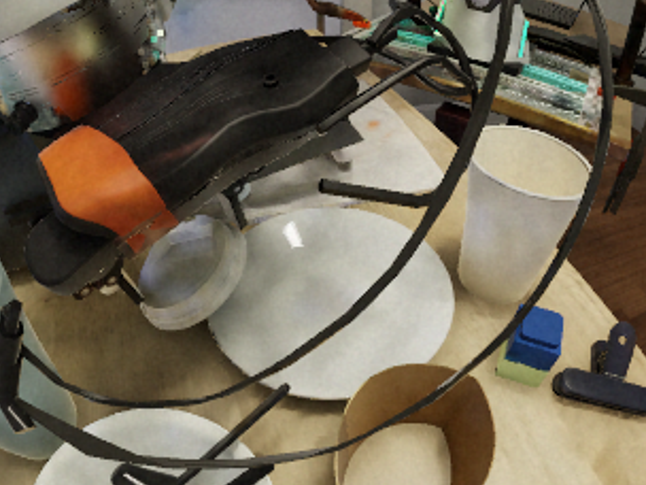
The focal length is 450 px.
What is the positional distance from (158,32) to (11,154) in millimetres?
181

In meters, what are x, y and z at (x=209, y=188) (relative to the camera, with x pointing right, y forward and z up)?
(-0.038, 0.149, 0.019)

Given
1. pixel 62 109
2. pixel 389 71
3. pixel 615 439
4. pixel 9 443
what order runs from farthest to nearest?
pixel 389 71 → pixel 615 439 → pixel 9 443 → pixel 62 109

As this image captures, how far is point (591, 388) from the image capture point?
25.2cm

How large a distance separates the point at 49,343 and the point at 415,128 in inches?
17.23

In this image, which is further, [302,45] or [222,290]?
[222,290]

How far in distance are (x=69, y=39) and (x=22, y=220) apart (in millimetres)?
225

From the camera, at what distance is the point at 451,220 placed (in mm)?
394

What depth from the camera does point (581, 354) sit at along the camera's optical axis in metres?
0.288

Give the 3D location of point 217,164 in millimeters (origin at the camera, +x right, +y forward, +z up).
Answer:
(-34, 143, 25)

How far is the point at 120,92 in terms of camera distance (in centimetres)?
16.3

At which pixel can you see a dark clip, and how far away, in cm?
(640, 403), 24.1 cm

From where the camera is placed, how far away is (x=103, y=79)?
15.4 cm

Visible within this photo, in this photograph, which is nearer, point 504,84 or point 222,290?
point 222,290

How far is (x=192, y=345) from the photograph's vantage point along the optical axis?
0.982ft

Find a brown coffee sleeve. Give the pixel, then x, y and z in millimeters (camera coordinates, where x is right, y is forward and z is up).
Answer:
[455,420], at (76, 235, -99)

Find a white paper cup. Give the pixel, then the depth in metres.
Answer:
(530,203), 0.246 metres

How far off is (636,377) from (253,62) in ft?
1.064

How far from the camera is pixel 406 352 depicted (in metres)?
0.278

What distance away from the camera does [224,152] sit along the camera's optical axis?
0.143m
